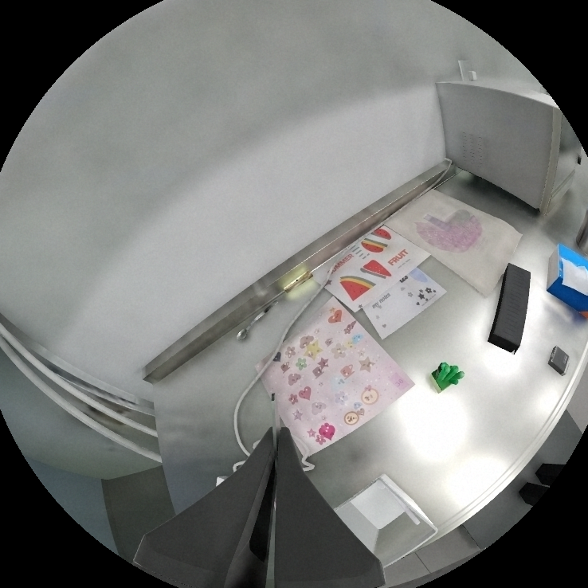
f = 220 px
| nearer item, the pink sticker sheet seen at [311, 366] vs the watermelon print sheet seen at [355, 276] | pink sticker sheet |
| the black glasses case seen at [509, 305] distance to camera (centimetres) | 22.9 |
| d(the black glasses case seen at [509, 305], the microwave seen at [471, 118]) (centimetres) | 48.4 |
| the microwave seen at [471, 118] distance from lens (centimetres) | 29.7 |
